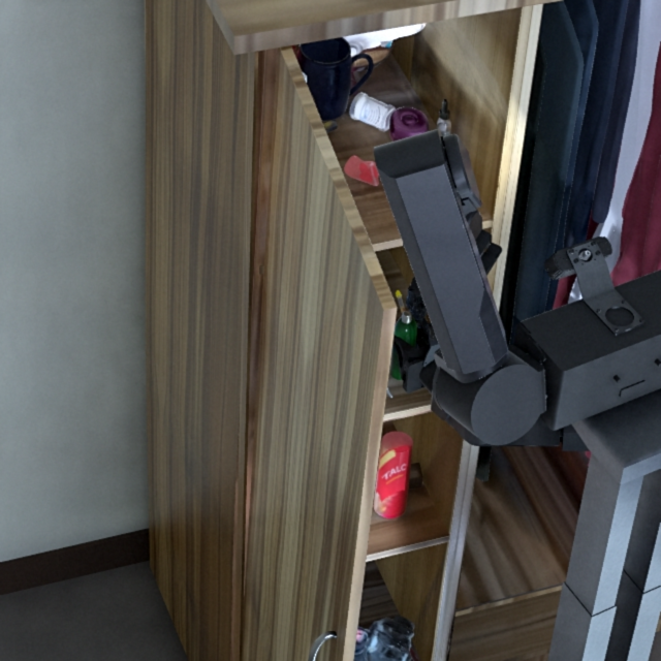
[request] How far back from the lens is the cupboard door at 308,388?
[reply] 282cm.
[request] The red container at 388,470 closer than the point at 276,86?
[reply] Nope.
[request] Order the translucent red wedge at 356,164 and the point at 650,326 by distance to the camera: which is closest?
[reply] The point at 650,326.
[request] Checking: how far is the point at 293,627 from my camera right now?
[reply] 313cm.
[request] Determine the additional camera distance of the white pill tub at 375,108 over the point at 580,277.
[reply] 46cm.
[request] Please compute the straight-line distance between the red container at 388,470 and the point at 293,627.
[reply] 53cm.
[request] i need the depth for the point at 134,157
[reply] 351cm.
[request] How far is the point at 295,169 from me, looking through this camera?
[reply] 272cm.
